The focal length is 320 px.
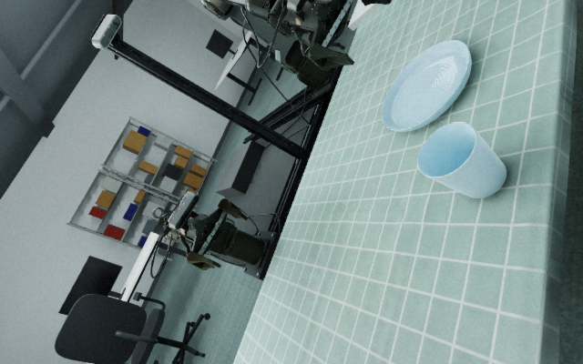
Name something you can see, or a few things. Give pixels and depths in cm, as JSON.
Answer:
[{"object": "blue cup", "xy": [475, 169], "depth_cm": 34.8}, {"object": "blue plate", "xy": [430, 85], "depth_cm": 57.4}]

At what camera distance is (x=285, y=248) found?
765 millimetres

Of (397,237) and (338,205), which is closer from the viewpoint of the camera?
(397,237)

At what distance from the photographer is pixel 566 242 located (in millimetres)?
939

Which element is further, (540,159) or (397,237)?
(397,237)

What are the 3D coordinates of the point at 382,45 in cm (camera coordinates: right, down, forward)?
(23.5, -35.5, 82.1)

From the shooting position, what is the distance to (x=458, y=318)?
354 millimetres

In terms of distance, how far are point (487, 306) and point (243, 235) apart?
573mm

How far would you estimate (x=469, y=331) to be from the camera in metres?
0.338

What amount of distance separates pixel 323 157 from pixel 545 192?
0.517m

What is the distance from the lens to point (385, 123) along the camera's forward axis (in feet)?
2.017

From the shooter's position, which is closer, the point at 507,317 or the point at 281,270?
the point at 507,317

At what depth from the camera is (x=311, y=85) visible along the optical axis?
1.047m

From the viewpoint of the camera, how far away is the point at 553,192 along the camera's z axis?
333 mm

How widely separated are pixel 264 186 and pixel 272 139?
0.884 feet

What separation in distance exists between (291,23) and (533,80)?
1.336 feet

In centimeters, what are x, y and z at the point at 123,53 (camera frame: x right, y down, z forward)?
(-41.3, -31.7, 77.8)

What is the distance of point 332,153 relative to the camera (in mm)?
781
